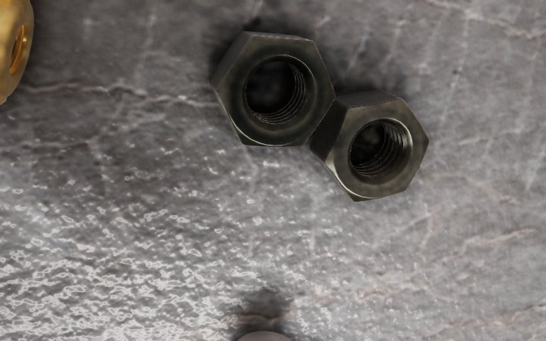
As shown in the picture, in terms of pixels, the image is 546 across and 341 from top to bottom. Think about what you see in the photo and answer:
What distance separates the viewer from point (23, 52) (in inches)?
3.89

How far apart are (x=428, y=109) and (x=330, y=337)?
6.2cm

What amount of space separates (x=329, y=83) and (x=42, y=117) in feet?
0.183

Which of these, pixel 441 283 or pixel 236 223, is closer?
pixel 236 223

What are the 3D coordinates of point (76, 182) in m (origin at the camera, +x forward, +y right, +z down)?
(0.113, -0.040, 0.003)

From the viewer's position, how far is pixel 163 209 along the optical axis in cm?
12.0

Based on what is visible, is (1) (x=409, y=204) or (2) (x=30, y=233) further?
(1) (x=409, y=204)

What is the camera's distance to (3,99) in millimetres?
95

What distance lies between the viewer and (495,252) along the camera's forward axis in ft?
0.484

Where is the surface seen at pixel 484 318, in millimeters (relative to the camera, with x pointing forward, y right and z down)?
(154, 59, 41)

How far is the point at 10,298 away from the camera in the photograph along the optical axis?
0.117 metres

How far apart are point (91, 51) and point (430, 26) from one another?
0.235 feet

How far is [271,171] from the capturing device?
0.123 meters

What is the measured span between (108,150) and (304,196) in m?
0.044

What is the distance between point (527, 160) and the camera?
14.0cm

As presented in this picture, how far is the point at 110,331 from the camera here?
12.6 centimetres
